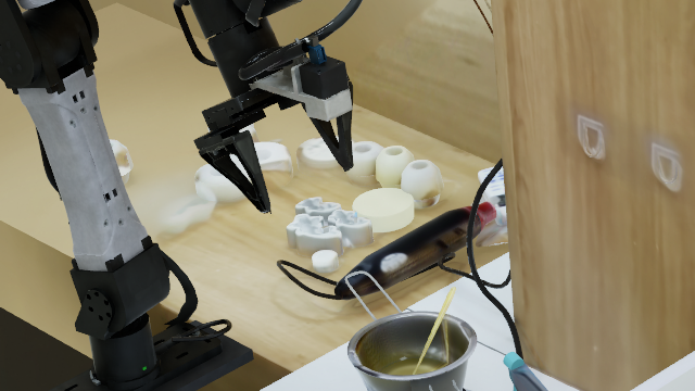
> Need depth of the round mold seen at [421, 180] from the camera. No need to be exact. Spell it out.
two hundred seventy-four centimetres
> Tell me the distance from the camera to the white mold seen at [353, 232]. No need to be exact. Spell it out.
two hundred sixty-nine centimetres
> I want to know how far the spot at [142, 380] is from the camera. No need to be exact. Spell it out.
two hundred forty-three centimetres
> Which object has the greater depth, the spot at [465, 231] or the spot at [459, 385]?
the spot at [465, 231]
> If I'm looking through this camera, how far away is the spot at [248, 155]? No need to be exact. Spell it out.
two hundred ten centimetres
